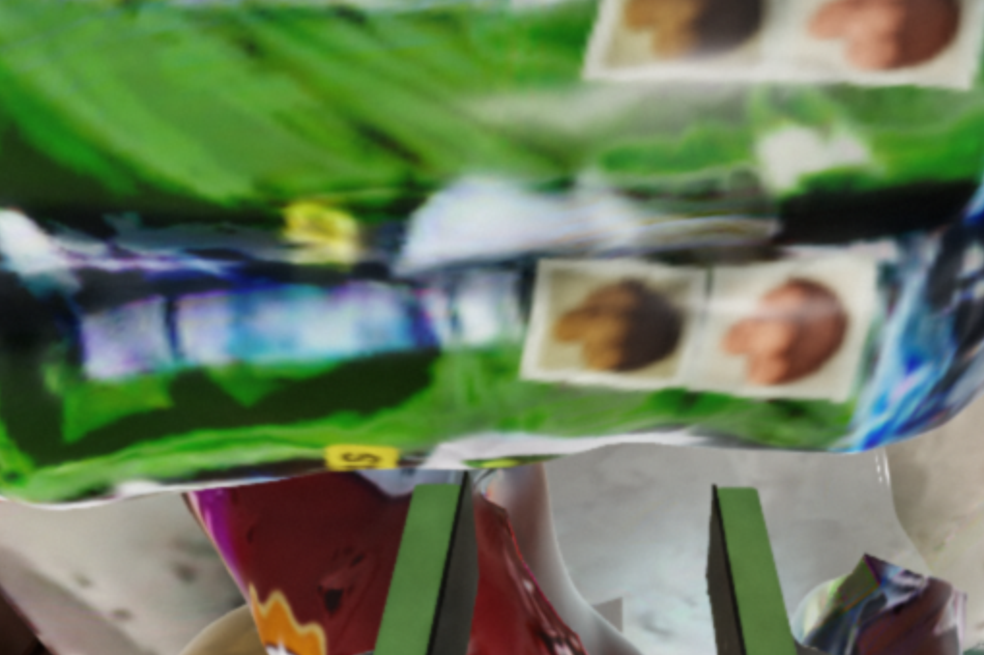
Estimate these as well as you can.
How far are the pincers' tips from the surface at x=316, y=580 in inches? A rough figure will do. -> It measures 4 inches.
